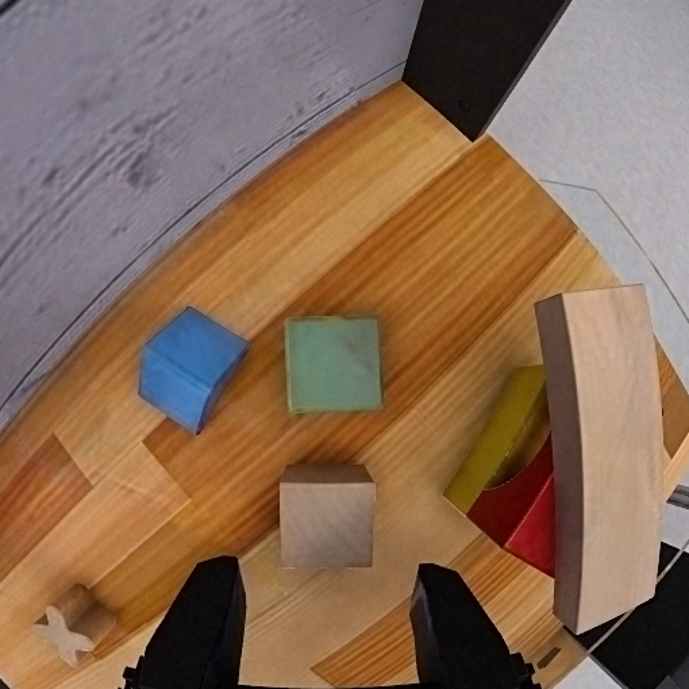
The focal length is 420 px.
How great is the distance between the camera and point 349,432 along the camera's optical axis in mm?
154

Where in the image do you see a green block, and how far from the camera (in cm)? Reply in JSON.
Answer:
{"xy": [324, 380], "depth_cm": 12.5}

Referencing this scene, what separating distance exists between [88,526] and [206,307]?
107 mm

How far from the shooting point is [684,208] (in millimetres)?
789

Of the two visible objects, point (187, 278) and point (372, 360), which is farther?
point (187, 278)

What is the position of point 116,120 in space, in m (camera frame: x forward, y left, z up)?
(0.080, 0.054, 0.054)

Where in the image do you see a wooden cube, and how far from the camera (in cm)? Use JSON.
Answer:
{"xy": [322, 507], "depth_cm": 12.2}

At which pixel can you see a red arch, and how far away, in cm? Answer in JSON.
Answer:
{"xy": [526, 519], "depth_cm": 9.6}

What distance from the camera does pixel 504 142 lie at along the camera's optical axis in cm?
75.8

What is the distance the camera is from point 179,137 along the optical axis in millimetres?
103

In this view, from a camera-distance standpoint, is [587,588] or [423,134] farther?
[423,134]

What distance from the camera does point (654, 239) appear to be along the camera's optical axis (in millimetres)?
770

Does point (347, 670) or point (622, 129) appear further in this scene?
point (622, 129)

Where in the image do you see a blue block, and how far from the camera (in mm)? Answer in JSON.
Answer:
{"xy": [183, 346], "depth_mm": 137}

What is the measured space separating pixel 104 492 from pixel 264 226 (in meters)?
0.127

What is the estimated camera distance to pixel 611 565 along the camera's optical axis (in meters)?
0.082

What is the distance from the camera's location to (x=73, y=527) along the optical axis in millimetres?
141

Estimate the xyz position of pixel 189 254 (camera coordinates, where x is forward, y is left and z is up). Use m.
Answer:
(0.155, 0.061, 0.036)

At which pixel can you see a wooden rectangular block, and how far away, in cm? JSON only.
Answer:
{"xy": [623, 401], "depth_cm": 8.5}

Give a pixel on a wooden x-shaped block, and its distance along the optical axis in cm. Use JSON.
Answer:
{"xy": [74, 619], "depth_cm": 12.1}

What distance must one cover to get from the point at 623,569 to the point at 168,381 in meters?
0.152

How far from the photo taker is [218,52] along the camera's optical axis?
0.085m

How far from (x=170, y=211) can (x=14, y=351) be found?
0.076 m
